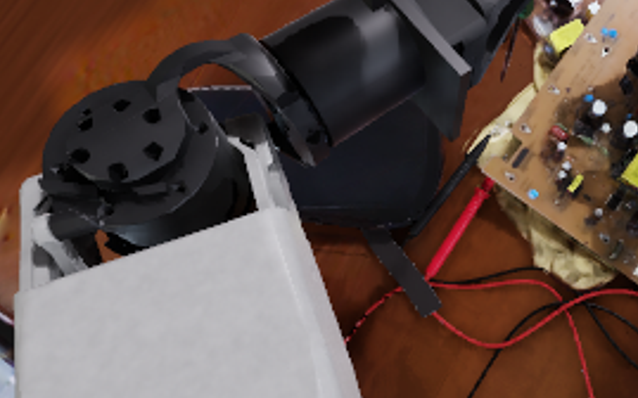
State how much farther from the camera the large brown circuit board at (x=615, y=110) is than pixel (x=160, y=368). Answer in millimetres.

Around 253 mm

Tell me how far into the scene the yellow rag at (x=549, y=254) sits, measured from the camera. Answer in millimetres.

Around 460 mm

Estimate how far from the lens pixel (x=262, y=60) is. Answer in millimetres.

Around 233 mm

